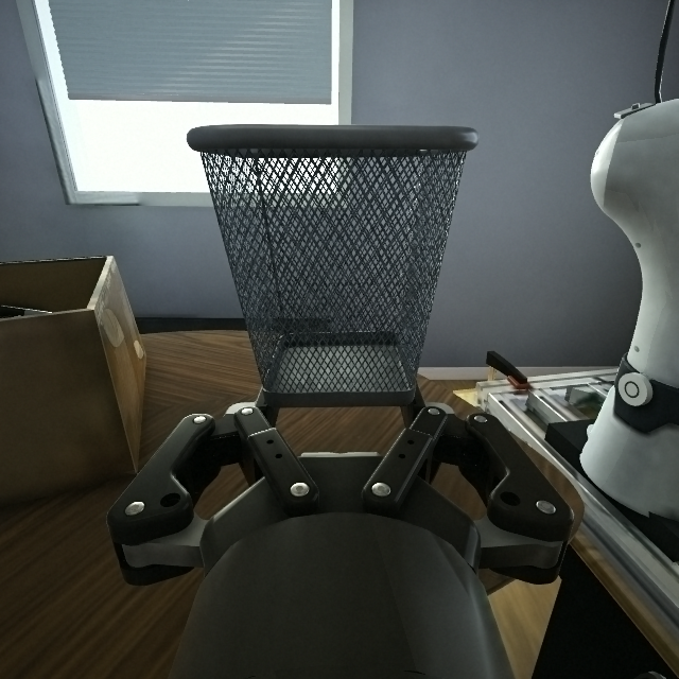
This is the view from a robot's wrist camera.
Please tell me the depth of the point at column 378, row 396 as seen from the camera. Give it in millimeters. ~172 millimeters
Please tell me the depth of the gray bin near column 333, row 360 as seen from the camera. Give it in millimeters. ~219 millimeters
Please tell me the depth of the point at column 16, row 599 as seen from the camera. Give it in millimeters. ~174 millimeters
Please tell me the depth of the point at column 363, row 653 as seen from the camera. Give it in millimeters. ~62 millimeters
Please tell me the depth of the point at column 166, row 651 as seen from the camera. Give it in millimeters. ~156 millimeters
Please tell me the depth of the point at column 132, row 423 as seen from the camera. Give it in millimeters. ~255 millimeters
